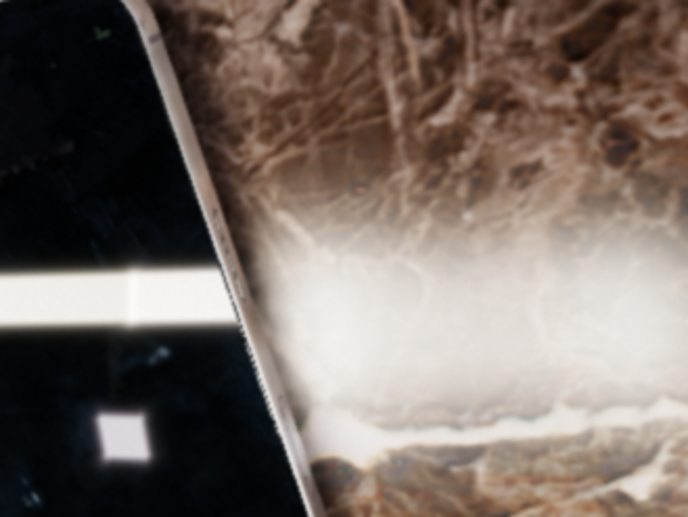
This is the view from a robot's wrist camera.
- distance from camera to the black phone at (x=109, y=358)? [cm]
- 21.1 centimetres.
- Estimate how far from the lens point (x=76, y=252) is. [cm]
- 20.4 centimetres.
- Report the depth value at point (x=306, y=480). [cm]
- 21.7 centimetres.
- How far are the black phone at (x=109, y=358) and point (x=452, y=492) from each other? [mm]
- 71 millimetres.
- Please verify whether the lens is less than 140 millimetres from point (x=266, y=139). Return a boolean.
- False
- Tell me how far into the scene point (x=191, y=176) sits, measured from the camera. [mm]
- 196 millimetres.
